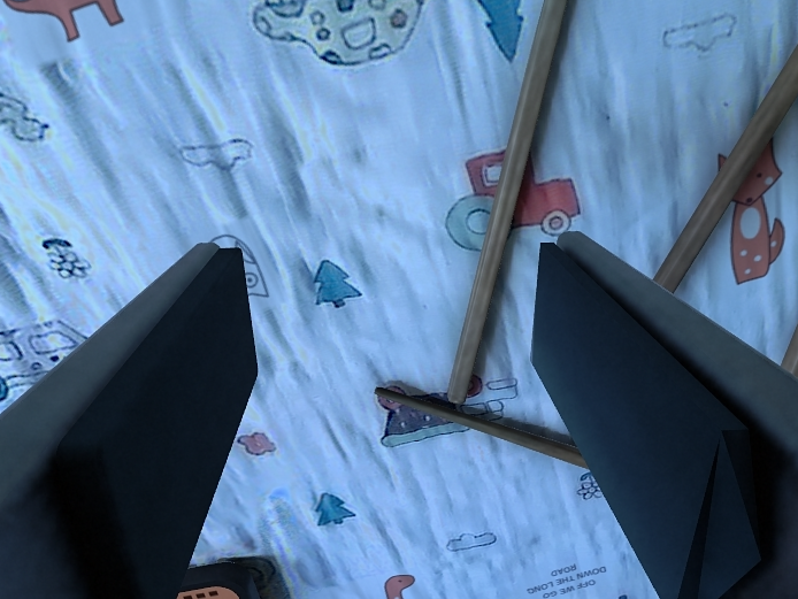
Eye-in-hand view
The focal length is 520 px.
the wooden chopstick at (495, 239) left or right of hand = Right
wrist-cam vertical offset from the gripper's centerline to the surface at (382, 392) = 81 mm down
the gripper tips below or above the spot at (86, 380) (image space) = Above
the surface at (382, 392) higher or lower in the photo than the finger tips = Lower
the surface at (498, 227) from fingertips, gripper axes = 39 mm right, 16 mm down, 93 mm forward
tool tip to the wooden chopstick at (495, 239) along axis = 93 mm
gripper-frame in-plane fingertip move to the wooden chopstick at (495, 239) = 39 mm right, 20 mm down
